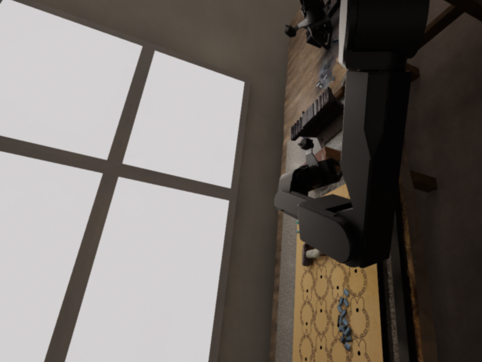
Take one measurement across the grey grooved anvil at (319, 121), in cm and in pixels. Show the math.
Physical size ≈ 13.7 cm
Edges: (306, 110), (335, 136)
Size in the image = sqrt((335 - 306)^2 + (136 - 110)^2) = 39 px
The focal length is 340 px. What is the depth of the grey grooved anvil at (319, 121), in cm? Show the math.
Depth = focal length * physical size / size in the image = 340 * 13.7 / 39 = 119.4 cm
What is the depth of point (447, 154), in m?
1.919
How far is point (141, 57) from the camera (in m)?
1.656
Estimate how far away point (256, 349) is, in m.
1.397
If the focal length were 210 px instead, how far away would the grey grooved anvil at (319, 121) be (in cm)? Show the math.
Depth = focal length * physical size / size in the image = 210 * 13.7 / 39 = 73.8 cm
